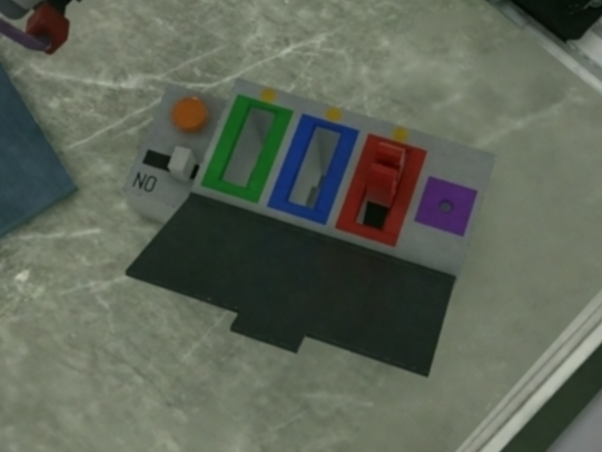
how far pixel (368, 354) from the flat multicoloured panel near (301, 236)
4.3 inches

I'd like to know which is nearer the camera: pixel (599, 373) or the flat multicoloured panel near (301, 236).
the flat multicoloured panel near (301, 236)

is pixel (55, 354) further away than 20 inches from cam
yep

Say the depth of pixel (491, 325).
25.2 inches

